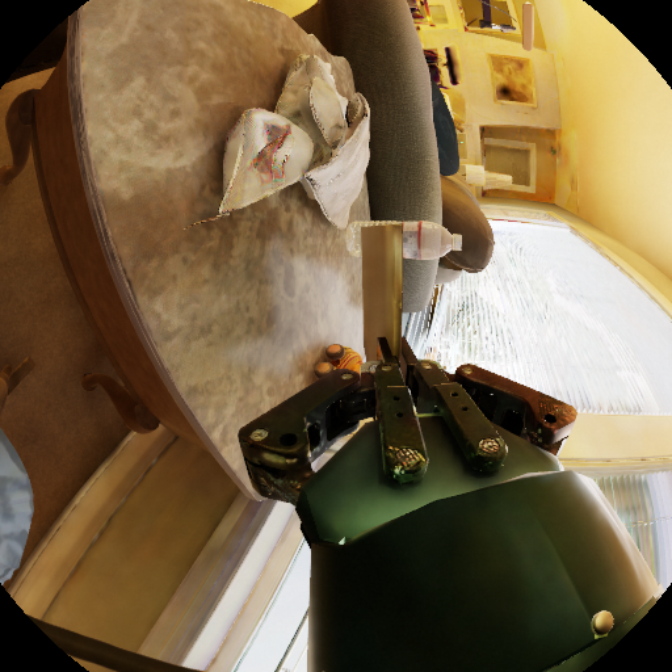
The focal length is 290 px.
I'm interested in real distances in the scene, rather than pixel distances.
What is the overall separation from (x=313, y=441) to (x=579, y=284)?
5.128 ft

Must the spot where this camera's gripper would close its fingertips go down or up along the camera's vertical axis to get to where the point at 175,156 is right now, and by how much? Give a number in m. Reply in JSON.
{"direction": "up", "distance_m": 0.139}

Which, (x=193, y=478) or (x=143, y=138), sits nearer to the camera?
(x=143, y=138)

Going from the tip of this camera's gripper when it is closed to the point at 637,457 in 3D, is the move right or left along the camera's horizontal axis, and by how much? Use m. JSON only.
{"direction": "right", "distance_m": 0.624}

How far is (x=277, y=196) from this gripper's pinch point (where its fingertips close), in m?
0.217

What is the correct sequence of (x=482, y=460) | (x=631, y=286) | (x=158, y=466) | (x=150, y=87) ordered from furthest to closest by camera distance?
(x=631, y=286) > (x=158, y=466) > (x=150, y=87) > (x=482, y=460)

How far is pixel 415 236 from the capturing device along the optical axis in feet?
1.362

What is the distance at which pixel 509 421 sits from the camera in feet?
0.350

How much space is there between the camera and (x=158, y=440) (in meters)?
0.625

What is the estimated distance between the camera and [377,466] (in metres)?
0.074

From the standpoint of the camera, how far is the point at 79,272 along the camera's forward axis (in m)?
0.247

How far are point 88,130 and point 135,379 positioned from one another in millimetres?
339

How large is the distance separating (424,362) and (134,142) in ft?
0.719

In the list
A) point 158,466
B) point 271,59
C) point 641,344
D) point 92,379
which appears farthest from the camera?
point 641,344

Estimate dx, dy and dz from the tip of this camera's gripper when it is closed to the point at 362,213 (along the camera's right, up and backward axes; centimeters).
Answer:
(2.2, 25.7, -37.1)

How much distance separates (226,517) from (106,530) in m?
0.337

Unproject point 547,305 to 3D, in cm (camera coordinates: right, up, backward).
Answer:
(86.2, 12.5, -94.3)

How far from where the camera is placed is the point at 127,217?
137 mm

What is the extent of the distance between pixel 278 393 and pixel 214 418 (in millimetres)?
107

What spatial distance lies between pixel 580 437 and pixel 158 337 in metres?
0.733

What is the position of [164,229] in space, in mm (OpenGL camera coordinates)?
(-119, 74, -166)

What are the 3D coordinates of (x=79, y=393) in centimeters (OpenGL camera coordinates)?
(-63.4, -14.1, -50.0)

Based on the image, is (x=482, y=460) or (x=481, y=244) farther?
(x=481, y=244)

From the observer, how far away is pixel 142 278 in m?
0.157

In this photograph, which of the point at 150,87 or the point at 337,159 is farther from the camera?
the point at 337,159

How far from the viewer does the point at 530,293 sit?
1032 mm

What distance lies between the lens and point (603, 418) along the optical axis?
1.466 ft
